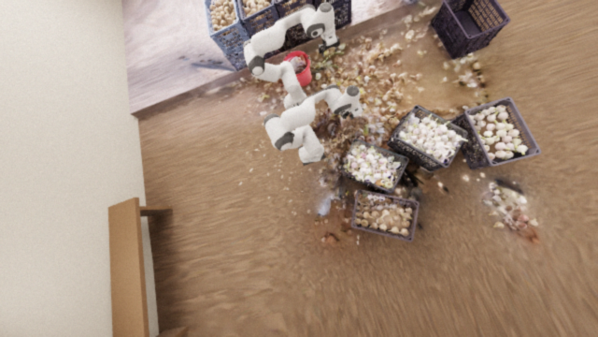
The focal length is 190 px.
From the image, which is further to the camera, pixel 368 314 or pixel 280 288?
pixel 280 288

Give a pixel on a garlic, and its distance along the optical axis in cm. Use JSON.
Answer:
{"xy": [495, 139], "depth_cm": 135.4}

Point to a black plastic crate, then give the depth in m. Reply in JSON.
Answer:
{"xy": [390, 143], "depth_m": 1.567}

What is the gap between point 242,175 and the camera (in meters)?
1.972

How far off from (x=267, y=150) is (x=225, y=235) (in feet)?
3.143

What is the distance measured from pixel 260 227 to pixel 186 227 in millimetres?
856

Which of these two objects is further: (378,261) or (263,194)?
(263,194)

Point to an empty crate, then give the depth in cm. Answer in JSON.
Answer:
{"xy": [468, 33], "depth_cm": 166.0}

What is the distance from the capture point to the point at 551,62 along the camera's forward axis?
58.52 inches

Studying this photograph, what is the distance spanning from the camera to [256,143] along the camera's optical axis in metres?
1.992

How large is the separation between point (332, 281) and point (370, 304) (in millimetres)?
331

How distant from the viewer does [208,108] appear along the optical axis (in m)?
2.217

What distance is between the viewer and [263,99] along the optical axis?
206.1 cm

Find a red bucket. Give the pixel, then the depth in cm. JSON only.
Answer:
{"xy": [303, 80], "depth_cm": 184.9}

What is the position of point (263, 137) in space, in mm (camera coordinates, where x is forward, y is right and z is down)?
(1984, -364, -325)

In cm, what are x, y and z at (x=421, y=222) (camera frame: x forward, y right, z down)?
(153.5, 98.7, 43.2)

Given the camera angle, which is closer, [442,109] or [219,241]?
[442,109]

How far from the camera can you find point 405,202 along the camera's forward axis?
143.5cm

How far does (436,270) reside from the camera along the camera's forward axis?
145.8 cm

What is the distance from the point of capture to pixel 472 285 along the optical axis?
4.562 ft

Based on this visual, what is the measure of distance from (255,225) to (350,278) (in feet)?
3.181
